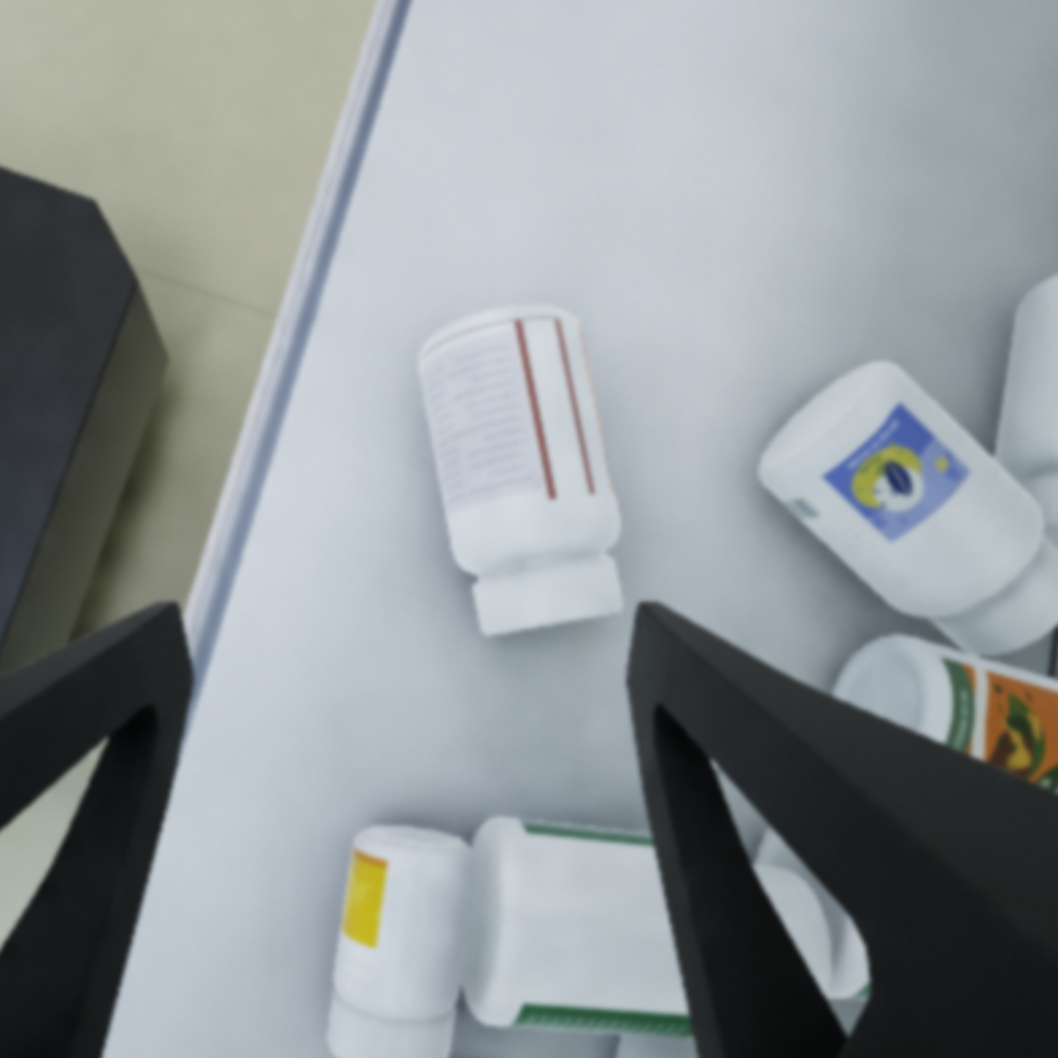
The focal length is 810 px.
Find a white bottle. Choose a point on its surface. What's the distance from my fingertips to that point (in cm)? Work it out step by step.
Where the fingertips would meet: at (408, 639), depth ≈ 11.4 cm
White bottle: at (497, 492), depth ≈ 20.7 cm
Ahead = object depth - fingertip depth = 20.7 - 11.4 = 9.3 cm
Right of the fingertips ≈ 1.9 cm
Down from the fingertips ≈ -2.8 cm
Distance = √(ahead² + right² + down²) = √(9.3² + 1.9² + (-2.8)²) = 9.9 cm
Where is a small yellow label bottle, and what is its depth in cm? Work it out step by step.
Location: (427, 883)
Edges: (391, 1016), (418, 828)
Size in pixels = √((418 - 391)² + (1016 - 828)²) = 190 px
Actual size ≈ 4.6 cm
Depth = focal length · actual size / size in pixels = 810 · 4.6 / 190 = 19.6 cm
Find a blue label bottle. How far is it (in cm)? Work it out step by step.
Location: (951, 546)
Edges: (807, 402), (1003, 592)
Size in pixels = √((1003 - 807)² + (592 - 402)²) = 273 px
Actual size ≈ 7.9 cm
Depth = focal length · actual size / size in pixels = 810 · 7.9 / 273 = 23.4 cm
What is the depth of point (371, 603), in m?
0.240
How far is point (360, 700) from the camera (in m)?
0.236
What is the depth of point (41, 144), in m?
1.014
